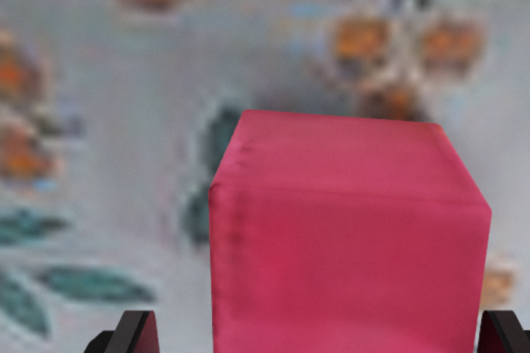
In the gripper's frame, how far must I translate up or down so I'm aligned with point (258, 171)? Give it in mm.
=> up by 42mm
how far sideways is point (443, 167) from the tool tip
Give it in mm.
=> right by 35mm
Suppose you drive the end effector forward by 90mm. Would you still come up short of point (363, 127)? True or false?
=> false
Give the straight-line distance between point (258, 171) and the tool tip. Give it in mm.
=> around 46mm
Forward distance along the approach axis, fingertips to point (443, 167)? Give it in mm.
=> around 21mm
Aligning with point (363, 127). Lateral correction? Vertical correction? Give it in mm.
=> right by 15mm, up by 40mm
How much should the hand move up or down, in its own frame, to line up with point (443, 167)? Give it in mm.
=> up by 38mm
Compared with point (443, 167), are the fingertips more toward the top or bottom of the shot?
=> bottom
